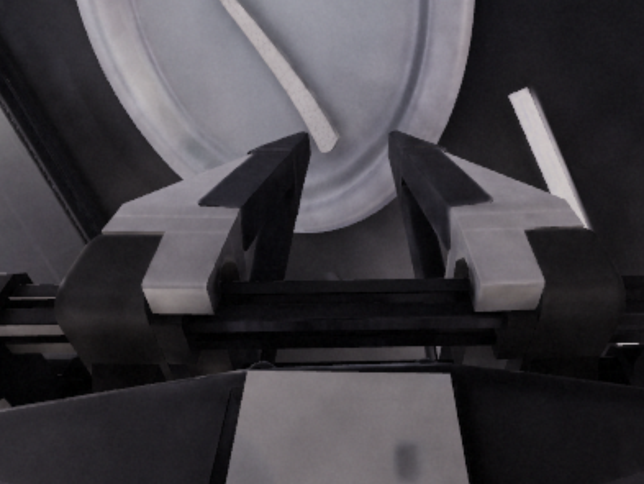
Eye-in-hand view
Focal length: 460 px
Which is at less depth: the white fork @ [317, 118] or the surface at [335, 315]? the surface at [335, 315]
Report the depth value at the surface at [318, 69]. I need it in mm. 231 mm
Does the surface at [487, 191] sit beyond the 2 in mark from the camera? yes
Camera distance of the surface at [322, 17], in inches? 8.4 in
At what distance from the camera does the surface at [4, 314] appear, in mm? 93 mm
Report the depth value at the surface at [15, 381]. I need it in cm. 9.9 cm
